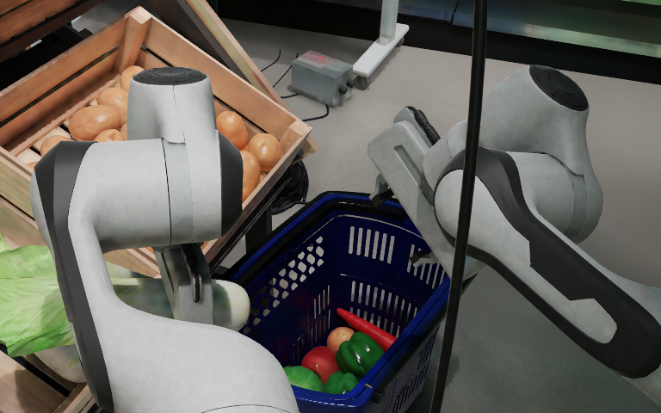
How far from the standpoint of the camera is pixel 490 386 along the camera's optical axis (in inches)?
61.12

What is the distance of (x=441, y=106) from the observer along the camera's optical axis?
2427 mm

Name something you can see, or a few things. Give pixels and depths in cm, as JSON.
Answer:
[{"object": "blue basket", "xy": [283, 323], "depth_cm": 141.6}, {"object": "grey box", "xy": [316, 81], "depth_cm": 238.8}]

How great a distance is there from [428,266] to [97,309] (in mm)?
920

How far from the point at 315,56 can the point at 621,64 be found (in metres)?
1.02

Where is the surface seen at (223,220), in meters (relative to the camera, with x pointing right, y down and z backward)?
(-0.094, 0.012, -0.684)

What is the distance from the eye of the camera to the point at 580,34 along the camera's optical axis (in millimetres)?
2557

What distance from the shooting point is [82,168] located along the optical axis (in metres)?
0.65

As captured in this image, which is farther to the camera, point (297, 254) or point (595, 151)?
point (595, 151)

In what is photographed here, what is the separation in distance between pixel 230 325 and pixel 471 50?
2.01 m

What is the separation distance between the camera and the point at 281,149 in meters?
1.37

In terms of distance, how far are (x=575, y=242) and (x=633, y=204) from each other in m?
1.39

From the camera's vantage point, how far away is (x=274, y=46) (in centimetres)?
272.0

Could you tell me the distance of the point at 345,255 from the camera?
1503mm

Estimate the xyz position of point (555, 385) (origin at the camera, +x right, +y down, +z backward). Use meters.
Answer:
(0.449, 0.358, -1.559)

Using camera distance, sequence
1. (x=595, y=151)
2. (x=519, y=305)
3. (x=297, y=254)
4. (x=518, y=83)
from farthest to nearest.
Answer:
(x=595, y=151), (x=519, y=305), (x=297, y=254), (x=518, y=83)

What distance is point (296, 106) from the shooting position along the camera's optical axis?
2401 millimetres

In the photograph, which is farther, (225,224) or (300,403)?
(300,403)
